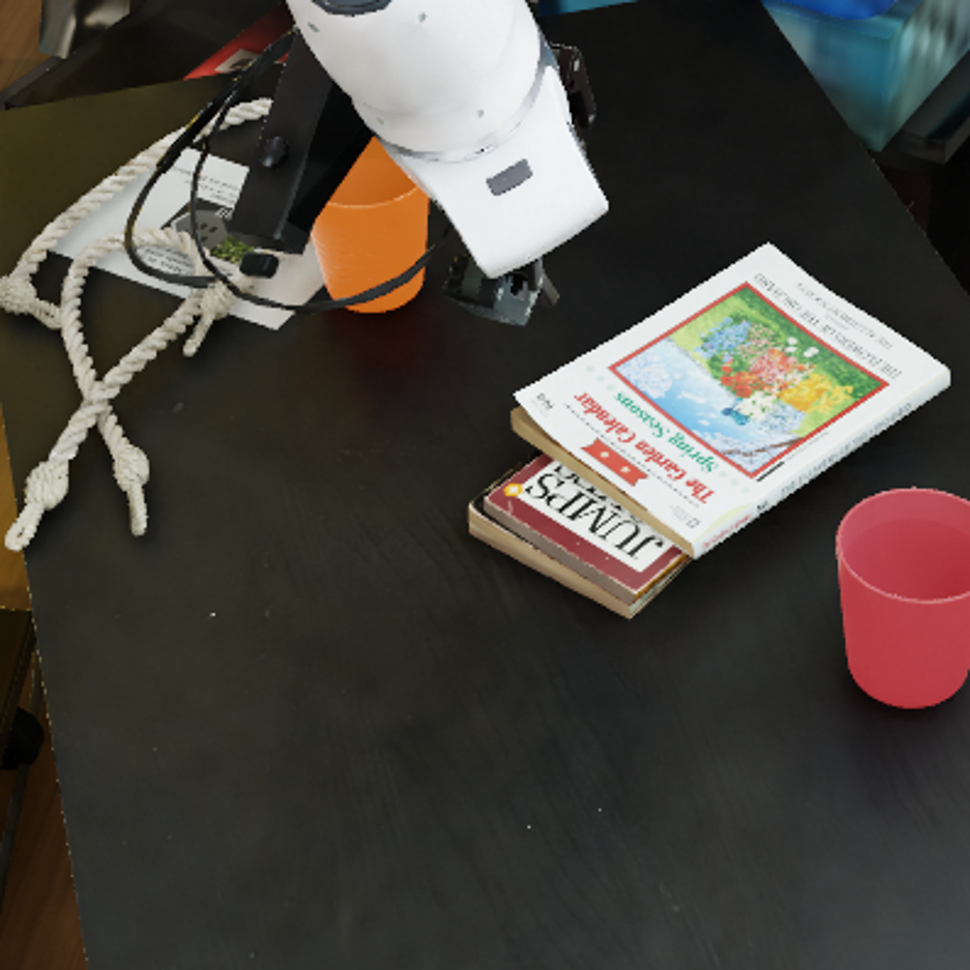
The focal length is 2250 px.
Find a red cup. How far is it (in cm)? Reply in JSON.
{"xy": [888, 550], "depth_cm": 107.2}
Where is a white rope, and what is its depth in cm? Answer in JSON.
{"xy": [128, 465], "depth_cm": 118.2}
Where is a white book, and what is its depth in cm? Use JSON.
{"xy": [748, 438], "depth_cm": 115.5}
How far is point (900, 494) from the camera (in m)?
1.05
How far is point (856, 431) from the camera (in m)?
1.16
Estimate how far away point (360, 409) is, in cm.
124.3
